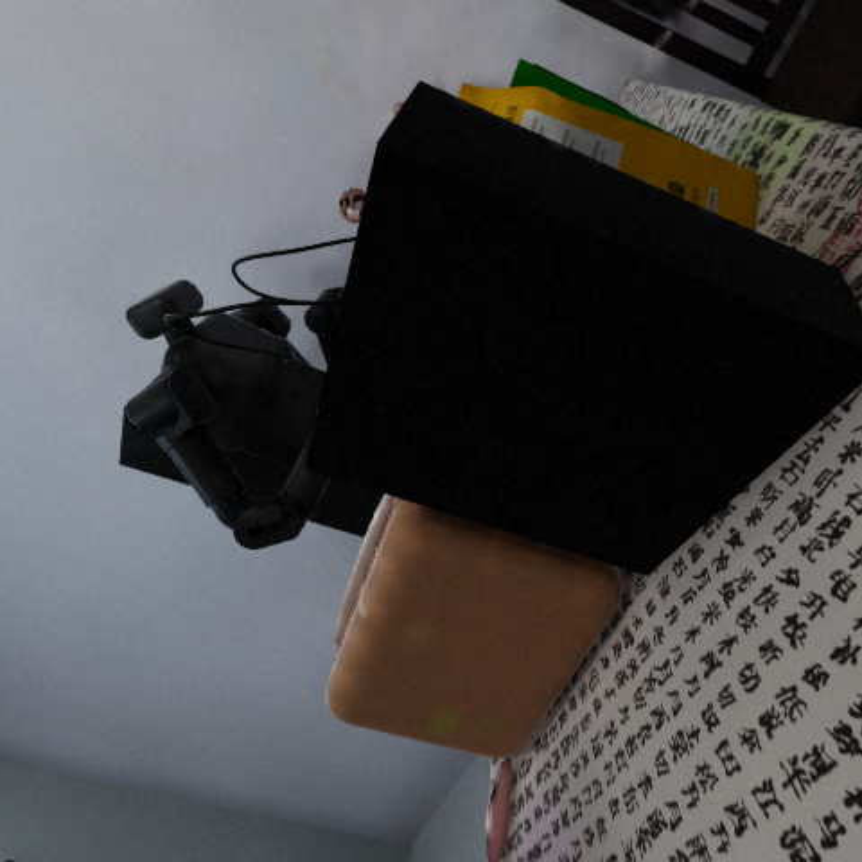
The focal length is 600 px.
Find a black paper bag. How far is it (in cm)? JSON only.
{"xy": [620, 390], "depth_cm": 39.0}
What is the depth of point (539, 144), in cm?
37.1
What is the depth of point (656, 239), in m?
0.341
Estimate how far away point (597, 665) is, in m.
0.573
